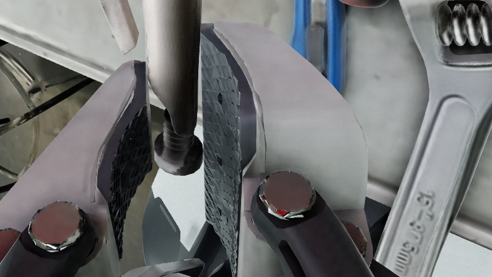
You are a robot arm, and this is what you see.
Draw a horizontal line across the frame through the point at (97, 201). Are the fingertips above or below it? Above.
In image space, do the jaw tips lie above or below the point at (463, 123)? Above.
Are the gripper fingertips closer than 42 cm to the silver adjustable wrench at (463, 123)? Yep.
